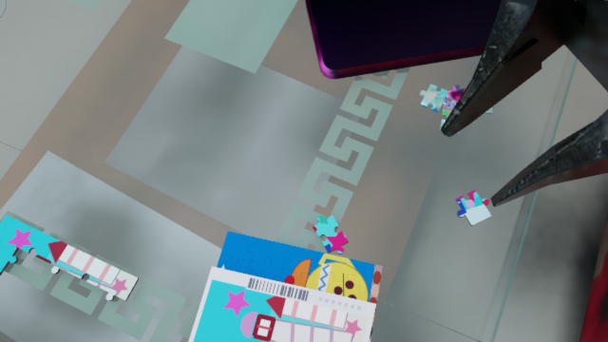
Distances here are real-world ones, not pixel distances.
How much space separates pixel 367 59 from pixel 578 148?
180mm

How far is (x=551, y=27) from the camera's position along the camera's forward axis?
25.6 cm

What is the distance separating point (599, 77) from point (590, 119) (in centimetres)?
65.1

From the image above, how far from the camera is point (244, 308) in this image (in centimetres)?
32.3

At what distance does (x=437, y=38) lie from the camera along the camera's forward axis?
0.389 m

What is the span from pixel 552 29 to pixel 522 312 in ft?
1.879

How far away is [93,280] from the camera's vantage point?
1.092 ft

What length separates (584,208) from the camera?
79.1cm

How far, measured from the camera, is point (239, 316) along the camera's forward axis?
1.052 feet

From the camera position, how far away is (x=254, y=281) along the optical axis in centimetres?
32.8

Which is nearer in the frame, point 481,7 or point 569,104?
point 481,7

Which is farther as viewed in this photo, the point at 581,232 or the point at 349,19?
the point at 581,232

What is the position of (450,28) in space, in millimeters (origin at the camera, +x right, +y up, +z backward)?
(109, 105, -392)

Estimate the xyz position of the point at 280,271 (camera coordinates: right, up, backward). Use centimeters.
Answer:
(-1.5, -6.3, -33.2)

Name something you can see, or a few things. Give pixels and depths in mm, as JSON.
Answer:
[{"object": "blue picture card", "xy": [262, 262], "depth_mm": 335}]

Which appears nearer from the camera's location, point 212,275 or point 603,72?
point 603,72

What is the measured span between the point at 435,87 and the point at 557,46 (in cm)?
10.4

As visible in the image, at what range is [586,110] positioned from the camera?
33.65 inches
